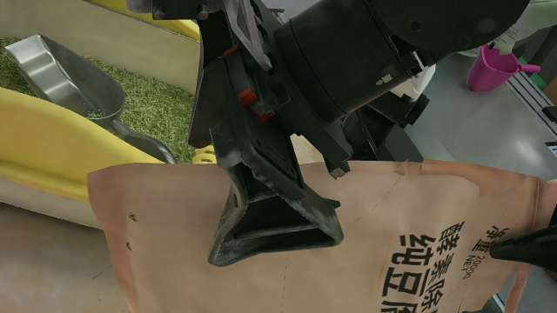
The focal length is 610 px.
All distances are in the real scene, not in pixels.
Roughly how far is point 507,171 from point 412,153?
496 millimetres

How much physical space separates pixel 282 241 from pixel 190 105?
1.509ft

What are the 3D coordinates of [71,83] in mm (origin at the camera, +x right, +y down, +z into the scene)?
(-239, -84, 702)

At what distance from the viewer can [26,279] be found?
556 millimetres

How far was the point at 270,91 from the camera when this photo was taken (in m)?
0.27

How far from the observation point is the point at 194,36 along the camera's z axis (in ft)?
2.33

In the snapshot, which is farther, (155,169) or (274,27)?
(155,169)

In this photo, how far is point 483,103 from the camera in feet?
3.62

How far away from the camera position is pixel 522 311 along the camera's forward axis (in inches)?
30.43

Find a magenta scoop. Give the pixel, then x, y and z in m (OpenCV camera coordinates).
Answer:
(488, 63), at (0.386, -0.172, 1.113)

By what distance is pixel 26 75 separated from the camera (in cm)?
64.5

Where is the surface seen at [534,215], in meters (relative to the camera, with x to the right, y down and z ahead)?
(0.174, 0.040, 0.411)

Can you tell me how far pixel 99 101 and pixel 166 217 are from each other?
0.38 meters

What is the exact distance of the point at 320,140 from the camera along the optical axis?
305mm

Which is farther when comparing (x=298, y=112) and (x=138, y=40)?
(x=138, y=40)

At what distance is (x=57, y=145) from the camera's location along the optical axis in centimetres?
52.0

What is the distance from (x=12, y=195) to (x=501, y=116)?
0.84 m

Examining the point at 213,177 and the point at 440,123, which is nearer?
the point at 213,177

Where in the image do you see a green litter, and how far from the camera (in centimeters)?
(177, 133), 72.5 centimeters
